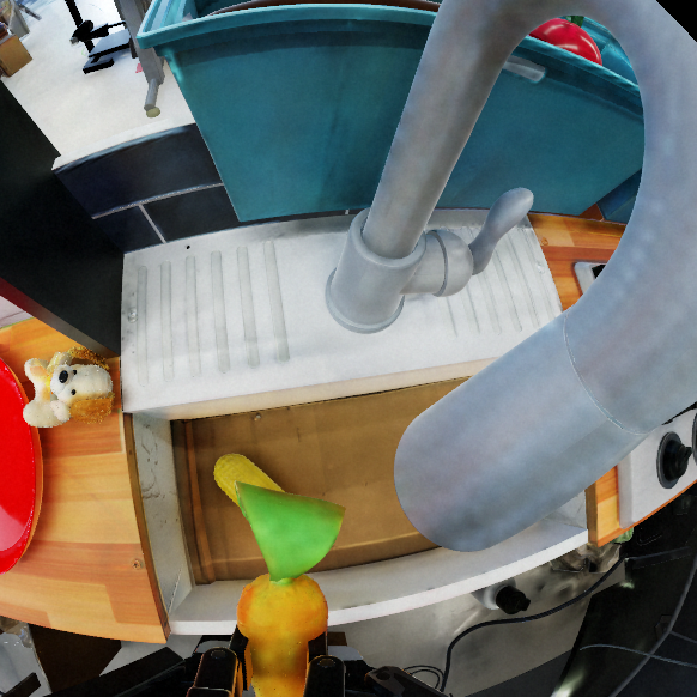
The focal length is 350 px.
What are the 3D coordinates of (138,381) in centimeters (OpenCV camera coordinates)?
(-13.2, 1.9, 19.4)

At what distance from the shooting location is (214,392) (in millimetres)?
199

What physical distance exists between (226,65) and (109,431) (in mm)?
209

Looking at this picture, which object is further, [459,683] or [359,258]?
[459,683]

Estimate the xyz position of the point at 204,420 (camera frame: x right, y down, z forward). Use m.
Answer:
(-0.126, 0.063, 0.287)

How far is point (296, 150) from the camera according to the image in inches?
5.05

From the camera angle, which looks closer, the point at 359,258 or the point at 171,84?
the point at 359,258

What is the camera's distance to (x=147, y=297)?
209 mm

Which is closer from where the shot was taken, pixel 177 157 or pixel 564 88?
pixel 564 88

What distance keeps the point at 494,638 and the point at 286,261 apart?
1.003m

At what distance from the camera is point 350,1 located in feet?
0.324

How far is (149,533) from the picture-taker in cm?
18.4

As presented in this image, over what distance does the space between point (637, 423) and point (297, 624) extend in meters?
0.119

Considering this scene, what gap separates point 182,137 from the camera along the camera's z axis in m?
0.140

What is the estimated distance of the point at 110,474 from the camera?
0.577ft

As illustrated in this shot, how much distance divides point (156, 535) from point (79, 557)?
60mm

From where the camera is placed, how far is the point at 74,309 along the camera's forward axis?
0.146 m
